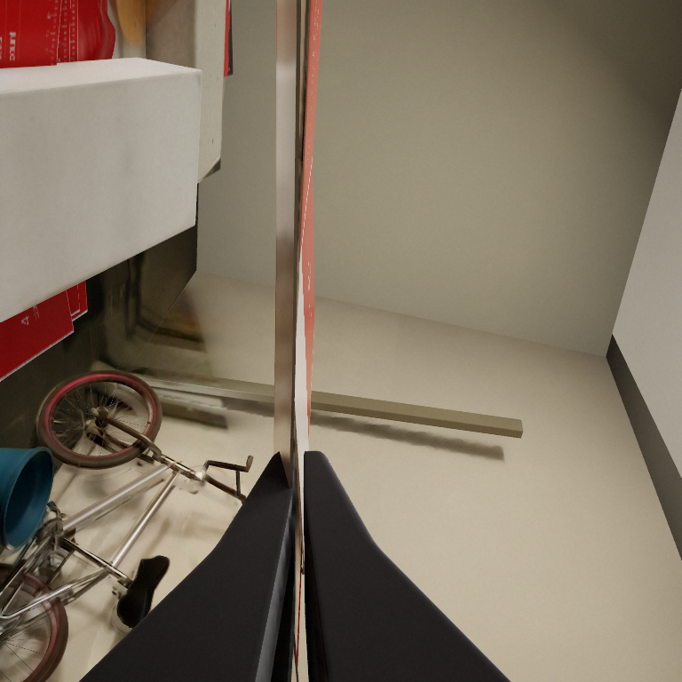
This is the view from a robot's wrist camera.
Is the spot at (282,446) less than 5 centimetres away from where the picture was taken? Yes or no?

No

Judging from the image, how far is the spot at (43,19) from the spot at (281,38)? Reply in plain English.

I'd say 40.2 centimetres.

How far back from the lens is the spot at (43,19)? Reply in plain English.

Its depth is about 40.9 centimetres.

